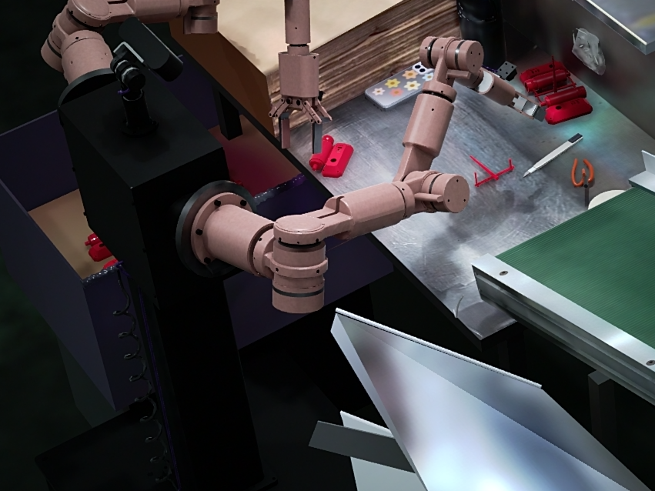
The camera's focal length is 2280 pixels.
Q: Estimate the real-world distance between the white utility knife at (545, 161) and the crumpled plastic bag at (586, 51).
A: I get 0.24 metres.
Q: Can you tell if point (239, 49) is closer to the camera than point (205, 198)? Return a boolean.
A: false
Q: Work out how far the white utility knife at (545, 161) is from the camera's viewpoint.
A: 4.33 metres from the camera.
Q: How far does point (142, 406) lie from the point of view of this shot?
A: Roughly 4.68 metres from the viewpoint.
